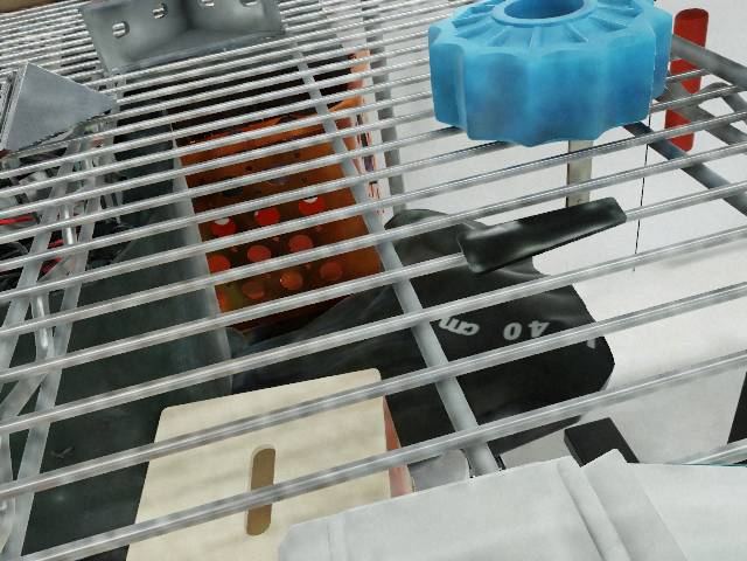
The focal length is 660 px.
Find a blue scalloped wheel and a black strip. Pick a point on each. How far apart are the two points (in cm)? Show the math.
Blue scalloped wheel: at (593, 48), depth ≈ 20.1 cm
Black strip: at (591, 216), depth ≈ 18.7 cm
Offset in the image plane ≈ 5.3 cm
Depth offset = 20.1 - 18.7 = 1.4 cm
Total distance = √(offset in the image plane² + depth offset²) = √(5.3² + 1.4²) = 5.5 cm
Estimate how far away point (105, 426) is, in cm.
43.0
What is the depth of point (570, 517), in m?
0.074
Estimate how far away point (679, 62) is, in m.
0.428
